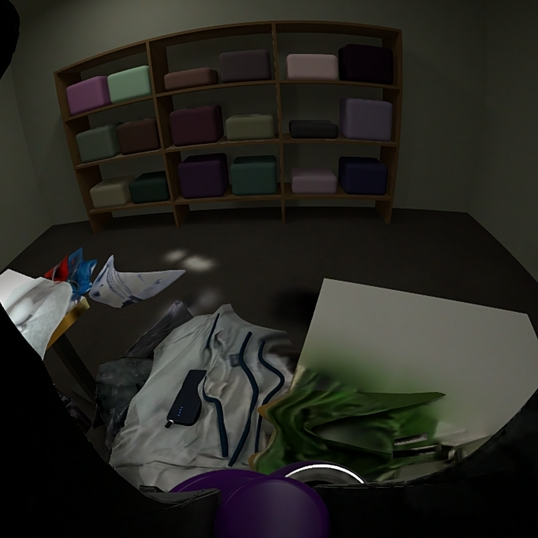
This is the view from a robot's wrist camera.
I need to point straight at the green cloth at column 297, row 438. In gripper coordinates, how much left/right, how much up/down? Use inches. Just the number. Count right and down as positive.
3.0, 8.0
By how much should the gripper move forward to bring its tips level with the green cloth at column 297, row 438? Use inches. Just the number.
12.8
